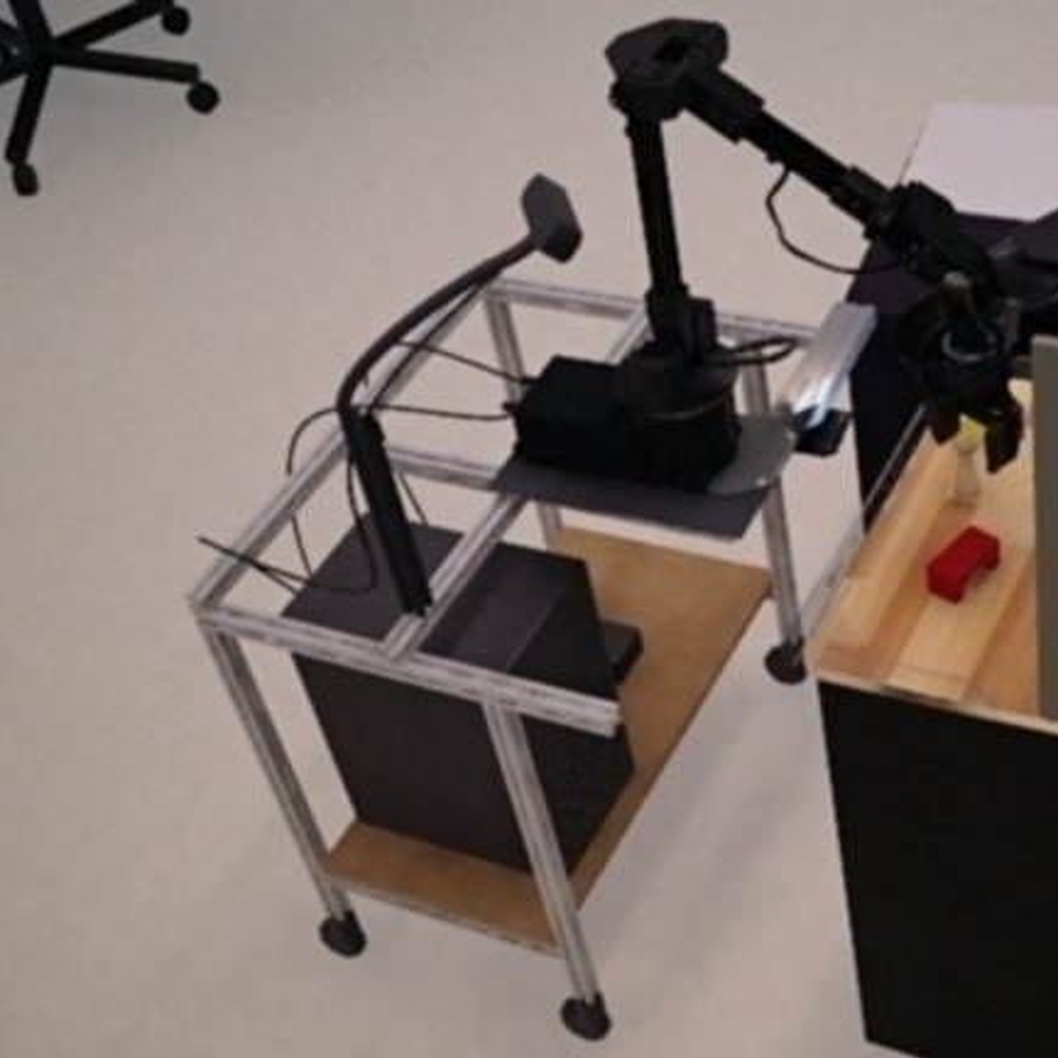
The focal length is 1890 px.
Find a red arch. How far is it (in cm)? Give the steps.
Pixel: (985, 549)
Opposite edges: (933, 592), (993, 536)
Size in pixels = √((993 − 933)² + (592 − 536)²) = 82 px
Real size ≈ 6.7 cm
Distance = focal length × real size / size in pixels = 1890 × 6.7 / 82 = 154.4 cm
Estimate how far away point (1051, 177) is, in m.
2.057
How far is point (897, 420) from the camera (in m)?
2.020
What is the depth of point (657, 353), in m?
1.575
